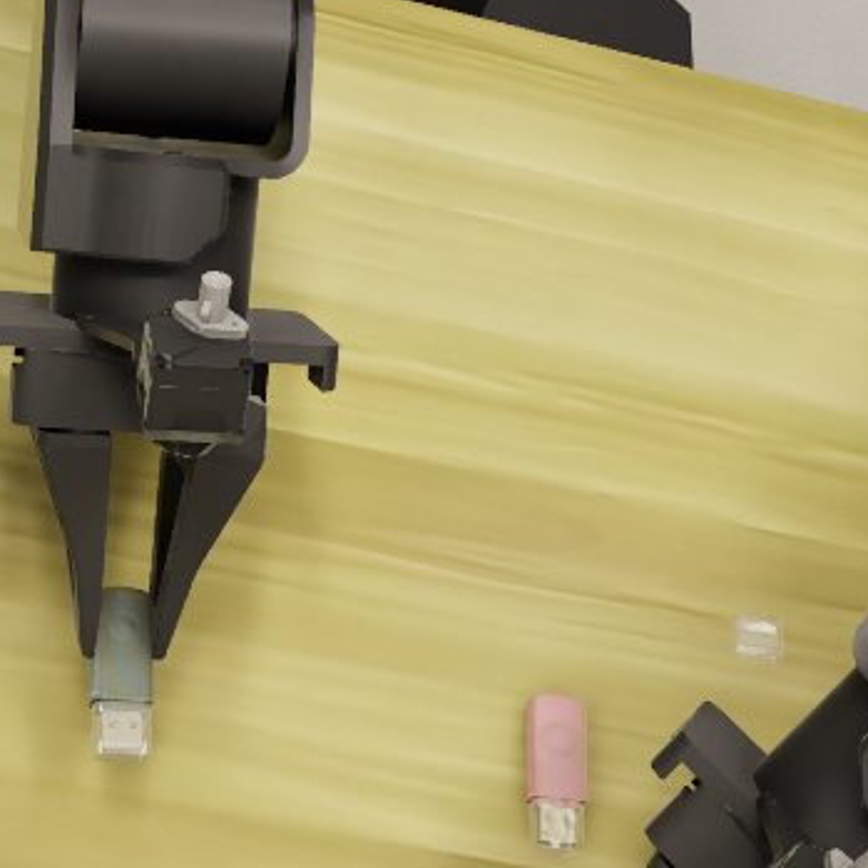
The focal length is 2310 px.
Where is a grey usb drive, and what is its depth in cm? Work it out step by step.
Location: (113, 682)
Endpoints: (121, 587), (121, 701)
Size in the image = 701 - 587 = 114 px
Actual size ≈ 3.6 cm
Distance from the camera = focal length · actual size / size in the image = 2310 · 3.6 / 114 = 72.9 cm
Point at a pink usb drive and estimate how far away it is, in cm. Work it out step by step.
Location: (558, 712)
Endpoints: (557, 694), (557, 800)
Size in the image = 800 - 694 = 106 px
Actual size ≈ 3.6 cm
Distance from the camera = focal length · actual size / size in the image = 2310 · 3.6 / 106 = 78.5 cm
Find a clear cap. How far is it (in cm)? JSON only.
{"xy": [545, 834], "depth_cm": 72.7}
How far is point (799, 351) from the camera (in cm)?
85.0
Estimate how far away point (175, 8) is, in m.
0.63
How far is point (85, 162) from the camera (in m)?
0.63
